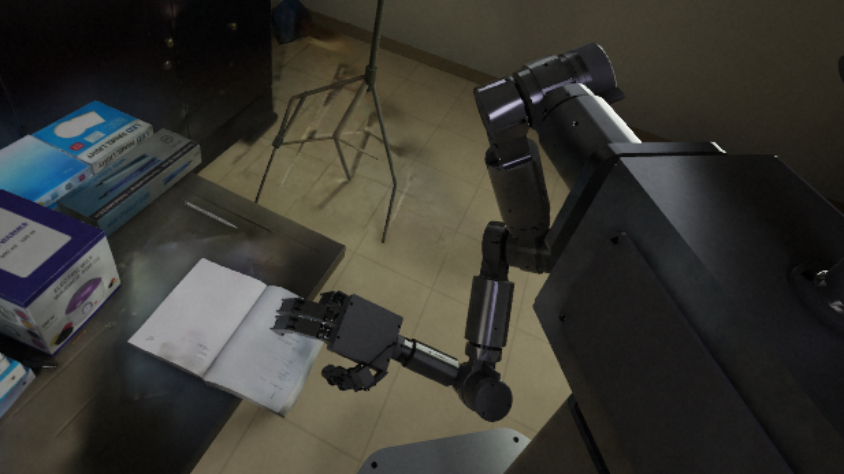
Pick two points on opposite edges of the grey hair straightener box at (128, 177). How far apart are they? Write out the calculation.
Real size ≈ 12.5 cm
Opposite edges: (116, 159), (147, 204)
Size in the image = √((147 − 116)² + (204 − 159)²) = 55 px
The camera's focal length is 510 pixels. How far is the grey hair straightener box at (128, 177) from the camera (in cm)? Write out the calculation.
Distance = focal length × real size ÷ size in the image = 510 × 12.5 ÷ 55 = 115.9 cm
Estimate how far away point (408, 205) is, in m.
2.23
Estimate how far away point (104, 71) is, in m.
1.51
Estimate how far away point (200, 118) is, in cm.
203.1
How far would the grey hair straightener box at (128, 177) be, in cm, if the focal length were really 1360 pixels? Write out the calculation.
Distance = focal length × real size ÷ size in the image = 1360 × 12.5 ÷ 55 = 309.1 cm
